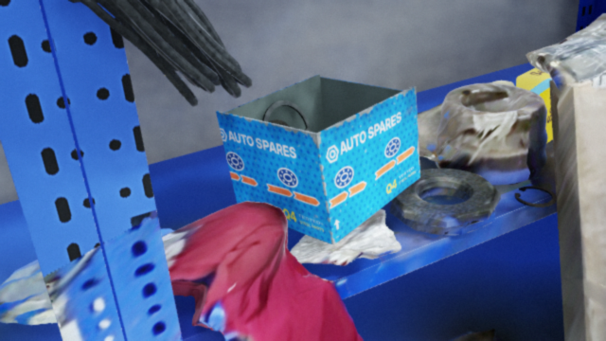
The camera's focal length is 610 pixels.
Where along the depth axis is the dark octagonal nut @ column 421, row 208, counting from the camera?
=> 0.647m.
Compute the depth of the dark circlip @ column 553, row 198 in camera coordinates.
=> 0.697m.
How far is the large circlip @ column 287, row 103 from me, looking through this camera?
=> 0.662m.
what is distance of the blue cardboard box @ column 367, row 163 to the camera
=> 0.575m.
What's the distance to the surface at column 383, row 214 from the camera position?
=> 0.633m.
how far past the surface at column 95, row 204 is the surface at column 419, row 129, depth-wise
=> 0.396m.
i need the depth for the surface at column 573, row 238
=> 0.698m.
